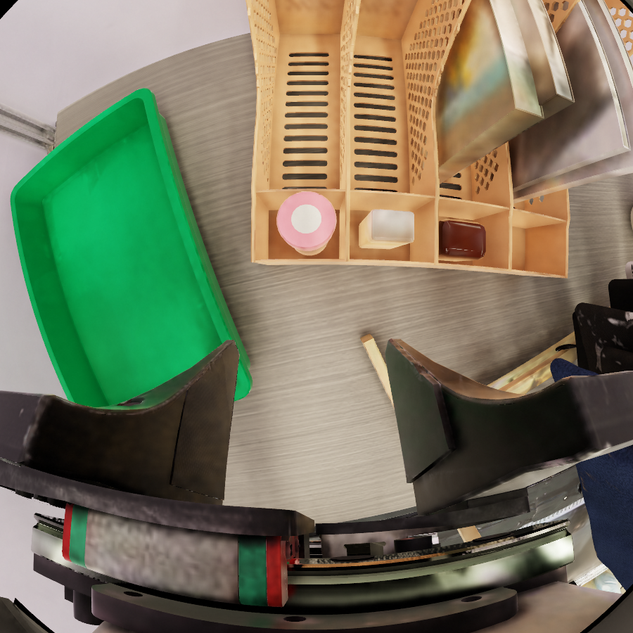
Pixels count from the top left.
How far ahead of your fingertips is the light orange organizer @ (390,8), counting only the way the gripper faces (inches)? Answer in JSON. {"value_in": 14.0}
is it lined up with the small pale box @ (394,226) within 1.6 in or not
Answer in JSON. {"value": false}
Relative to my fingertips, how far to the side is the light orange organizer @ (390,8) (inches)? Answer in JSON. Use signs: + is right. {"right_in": 3.4}
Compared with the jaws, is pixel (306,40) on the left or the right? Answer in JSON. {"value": "left"}
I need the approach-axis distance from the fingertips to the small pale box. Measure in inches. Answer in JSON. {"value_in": 5.5}
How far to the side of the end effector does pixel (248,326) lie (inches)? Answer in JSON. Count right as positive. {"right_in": -3.3}
